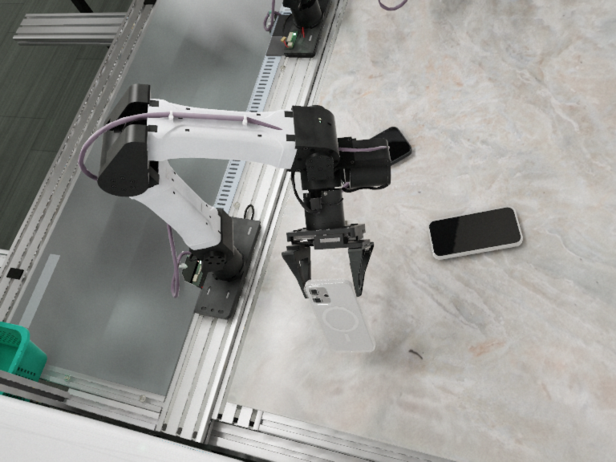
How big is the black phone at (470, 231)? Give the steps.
Real size ≈ 14.5 cm
Endpoints: (431, 239), (517, 223)
Size in pixels = √((517 - 431)² + (239 - 223)²) = 87 px
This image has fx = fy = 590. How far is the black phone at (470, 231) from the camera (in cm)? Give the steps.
Distance from the camera = focal length · real size / size in pixels = 590 · 14.5 / 87 = 98.3 cm
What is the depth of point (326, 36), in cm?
131.8
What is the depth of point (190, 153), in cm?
73.8
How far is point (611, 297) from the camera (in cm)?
91.6
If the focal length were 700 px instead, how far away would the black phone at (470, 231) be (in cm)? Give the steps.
Distance from the camera = focal length · real size / size in pixels = 700 · 14.5 / 87 = 116.7 cm
